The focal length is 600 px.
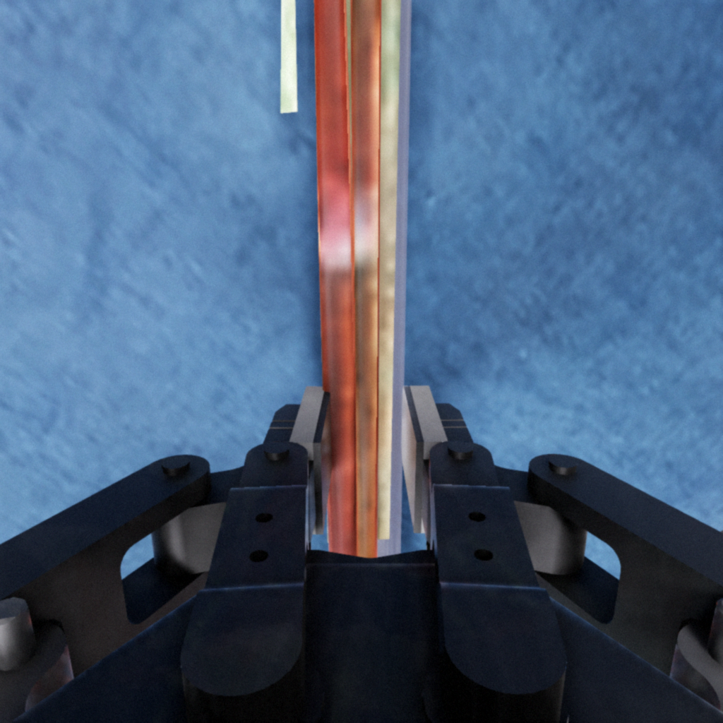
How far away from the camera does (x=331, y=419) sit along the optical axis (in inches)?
6.06

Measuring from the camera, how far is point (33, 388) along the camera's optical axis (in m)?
0.177

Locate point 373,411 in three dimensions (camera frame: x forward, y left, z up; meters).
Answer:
(0.154, -0.003, -0.013)

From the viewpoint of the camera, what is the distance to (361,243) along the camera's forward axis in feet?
0.462

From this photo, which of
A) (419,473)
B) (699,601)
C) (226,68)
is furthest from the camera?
(226,68)

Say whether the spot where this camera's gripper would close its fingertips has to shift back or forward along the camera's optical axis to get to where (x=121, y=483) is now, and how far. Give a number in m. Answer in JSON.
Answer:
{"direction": "back", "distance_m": 0.049}

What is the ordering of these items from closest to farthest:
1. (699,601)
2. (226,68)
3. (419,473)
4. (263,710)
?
1. (263,710)
2. (699,601)
3. (419,473)
4. (226,68)

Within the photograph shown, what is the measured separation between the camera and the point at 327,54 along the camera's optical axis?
0.128 meters

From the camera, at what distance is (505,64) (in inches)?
5.90

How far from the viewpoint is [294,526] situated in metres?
0.085

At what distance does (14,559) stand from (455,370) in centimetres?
12.1

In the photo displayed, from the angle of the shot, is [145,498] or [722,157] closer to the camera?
[145,498]

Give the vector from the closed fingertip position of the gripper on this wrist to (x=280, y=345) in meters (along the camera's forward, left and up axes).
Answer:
(0.017, 0.025, 0.023)

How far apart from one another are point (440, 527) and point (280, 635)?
30mm

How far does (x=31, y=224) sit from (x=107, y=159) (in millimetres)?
28

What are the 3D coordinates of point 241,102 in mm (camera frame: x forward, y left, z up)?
(153, 31, 66)

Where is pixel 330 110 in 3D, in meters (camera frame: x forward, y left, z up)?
(0.132, 0.007, 0.055)

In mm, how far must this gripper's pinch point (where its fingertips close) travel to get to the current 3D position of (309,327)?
36

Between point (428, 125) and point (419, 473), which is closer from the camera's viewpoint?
point (419, 473)

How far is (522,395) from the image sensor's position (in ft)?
0.584

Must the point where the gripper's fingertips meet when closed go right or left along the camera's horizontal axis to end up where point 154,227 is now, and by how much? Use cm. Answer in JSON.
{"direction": "left", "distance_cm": 5.8}

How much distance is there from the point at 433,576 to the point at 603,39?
137mm

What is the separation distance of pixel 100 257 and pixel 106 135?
0.105ft

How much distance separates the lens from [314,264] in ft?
0.543

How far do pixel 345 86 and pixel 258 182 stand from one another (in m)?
0.039

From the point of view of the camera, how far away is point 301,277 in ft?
0.547

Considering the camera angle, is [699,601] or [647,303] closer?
[699,601]
